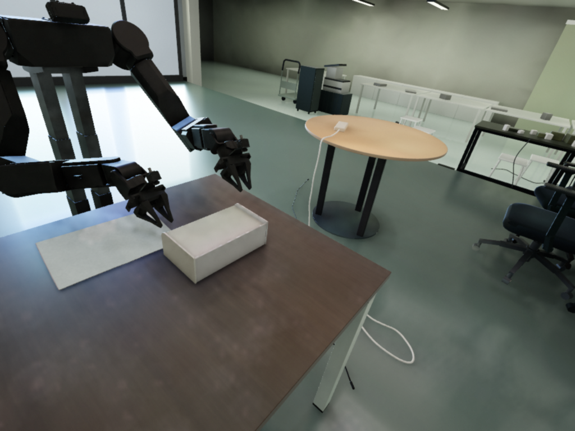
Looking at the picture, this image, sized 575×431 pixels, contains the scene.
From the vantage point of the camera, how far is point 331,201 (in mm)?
2705

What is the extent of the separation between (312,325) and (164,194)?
52.7cm

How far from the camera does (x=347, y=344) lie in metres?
0.957

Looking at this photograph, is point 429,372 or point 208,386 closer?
point 208,386

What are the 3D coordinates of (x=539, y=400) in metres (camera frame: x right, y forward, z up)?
(1.151, 1.348, -0.848)

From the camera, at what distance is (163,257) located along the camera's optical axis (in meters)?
0.779

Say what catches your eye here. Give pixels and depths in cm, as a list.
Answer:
- white drawer box (204, 237): 75.9 cm
- thin rectangular slab (64, 268): 70.2 cm

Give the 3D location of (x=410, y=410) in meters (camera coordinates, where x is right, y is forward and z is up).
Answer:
(0.520, 1.245, -0.824)

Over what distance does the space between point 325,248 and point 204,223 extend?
0.361 m

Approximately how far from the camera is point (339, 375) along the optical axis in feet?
3.536

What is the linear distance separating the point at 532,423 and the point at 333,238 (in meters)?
1.401

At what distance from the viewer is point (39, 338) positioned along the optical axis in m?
0.555

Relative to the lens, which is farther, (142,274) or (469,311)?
(469,311)

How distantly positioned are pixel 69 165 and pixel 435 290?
1980mm

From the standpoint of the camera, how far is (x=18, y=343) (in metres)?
0.542

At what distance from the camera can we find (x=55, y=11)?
30.93 inches

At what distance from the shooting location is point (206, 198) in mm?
1061
